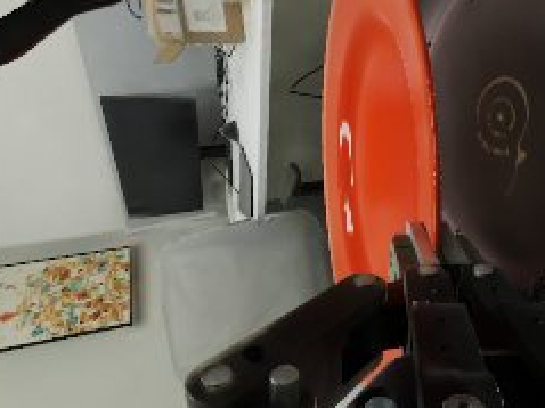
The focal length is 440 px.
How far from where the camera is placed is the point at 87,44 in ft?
5.954

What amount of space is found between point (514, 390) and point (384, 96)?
0.197 meters

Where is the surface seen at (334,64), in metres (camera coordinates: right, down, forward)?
(0.050, -0.107, 0.325)

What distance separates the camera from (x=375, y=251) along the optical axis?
0.955 feet

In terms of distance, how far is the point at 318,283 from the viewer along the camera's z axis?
4.980 ft

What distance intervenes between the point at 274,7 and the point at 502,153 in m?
1.741

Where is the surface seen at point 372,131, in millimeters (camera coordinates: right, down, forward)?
(69, -49, 278)

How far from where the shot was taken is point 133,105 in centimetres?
181.0

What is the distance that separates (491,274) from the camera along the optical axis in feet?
0.374

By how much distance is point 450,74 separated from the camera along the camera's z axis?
365 mm

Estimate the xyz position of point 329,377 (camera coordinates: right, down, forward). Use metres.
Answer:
(0.015, 0.042, 0.106)

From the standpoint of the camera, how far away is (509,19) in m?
0.288

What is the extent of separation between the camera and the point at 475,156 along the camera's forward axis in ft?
1.137

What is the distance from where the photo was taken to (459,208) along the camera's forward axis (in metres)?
0.379
